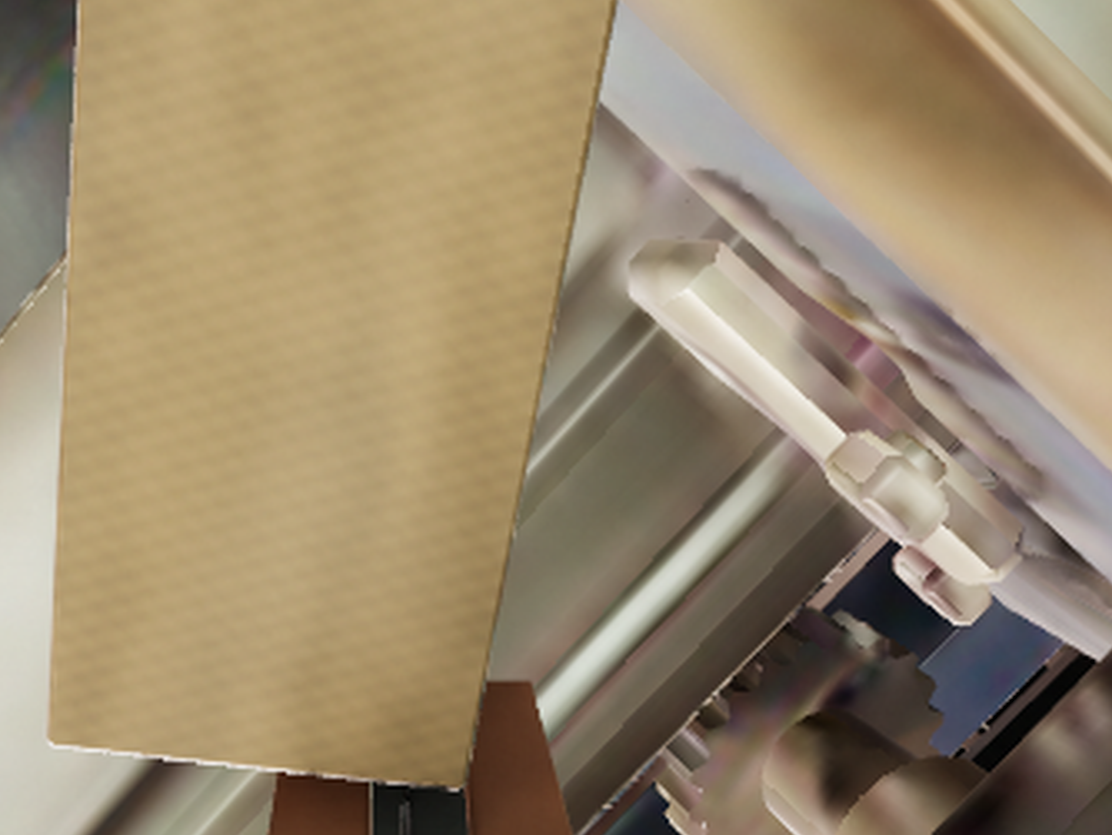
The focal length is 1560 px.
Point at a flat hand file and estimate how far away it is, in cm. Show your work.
Position in the image: (334, 128)
Opposite edges: (66, 250), (565, 273)
Size in pixels = √((565 - 66)² + (273 - 250)²) = 500 px
Real size ≈ 2.2 cm
Distance = focal length × real size / size in pixels = 1560 × 2.2 / 500 = 6.9 cm
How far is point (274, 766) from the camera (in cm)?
7.8
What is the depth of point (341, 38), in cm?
6.7
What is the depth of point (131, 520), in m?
0.07
